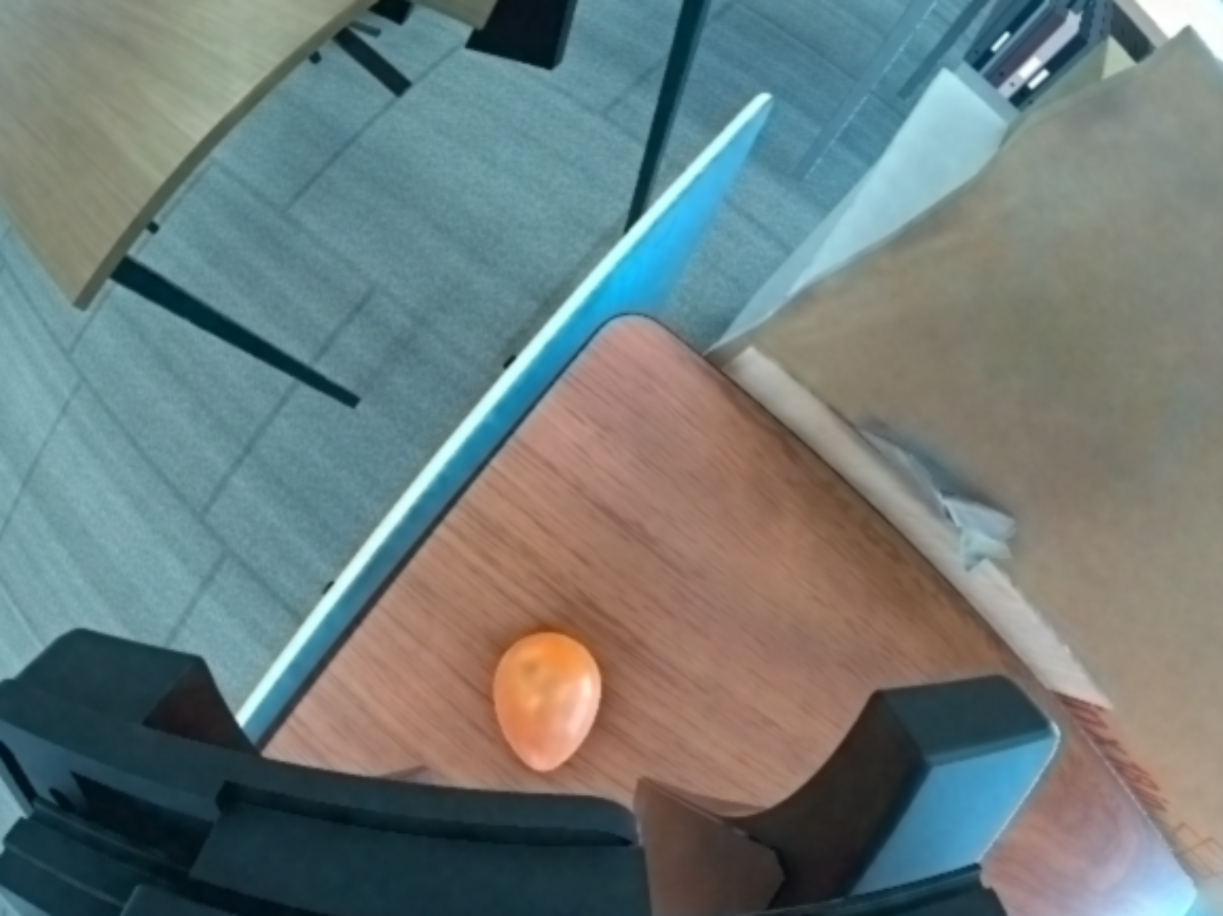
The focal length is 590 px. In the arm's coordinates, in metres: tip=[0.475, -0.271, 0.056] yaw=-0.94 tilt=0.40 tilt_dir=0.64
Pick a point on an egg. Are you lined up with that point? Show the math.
Egg: at (551, 671)
Going straight down, the gripper lands at: (535, 762)
Error right in the image ≈ 0.003 m
Error up in the image ≈ 0.031 m
Image right, in the arm's axes = (cos(yaw), sin(yaw)) = (cos(-0.94), sin(-0.94)) = (0.590, -0.808)
Image up, in the arm's axes = (-sin(yaw), cos(yaw)) = (0.808, 0.590)
Move = error right × image right + error up × image up = 0.003 × (0.590, -0.808) + 0.031 × (0.808, 0.590) = (0.027, 0.016) m
Target = tip + move = (0.475, -0.271) + (0.027, 0.016) = (0.502, -0.255) m
Length of the move = √(0.027² + 0.016²) = 0.031 m
Lined up (within 0.02 m)? 0.031 ≥ 0.02, so no
